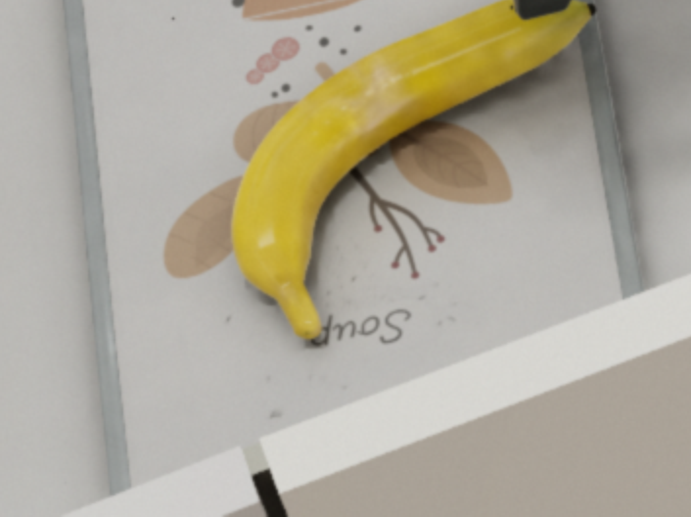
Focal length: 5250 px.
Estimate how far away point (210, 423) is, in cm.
211.7
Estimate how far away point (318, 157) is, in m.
2.156
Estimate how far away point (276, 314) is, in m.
2.147
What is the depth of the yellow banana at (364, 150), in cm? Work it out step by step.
True size ≈ 15.4 cm
Edges: (250, 282), (491, 4)
Size in pixels = √((491 − 250)² + (282 − 4)²) = 368 px
Distance from the camera = focal length × true size ÷ size in pixels = 5250 × 15.4 ÷ 368 = 219.7 cm
